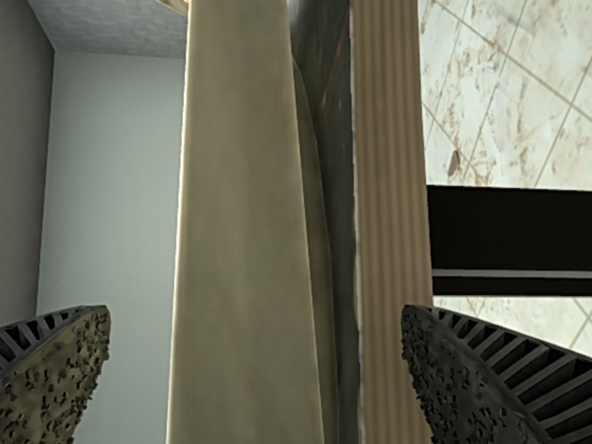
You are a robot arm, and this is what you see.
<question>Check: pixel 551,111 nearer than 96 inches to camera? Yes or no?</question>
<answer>yes</answer>
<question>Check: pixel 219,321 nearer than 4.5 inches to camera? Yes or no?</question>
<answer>yes</answer>
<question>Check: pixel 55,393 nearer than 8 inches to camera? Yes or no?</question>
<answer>yes</answer>
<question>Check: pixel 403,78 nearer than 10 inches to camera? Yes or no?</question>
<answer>yes</answer>
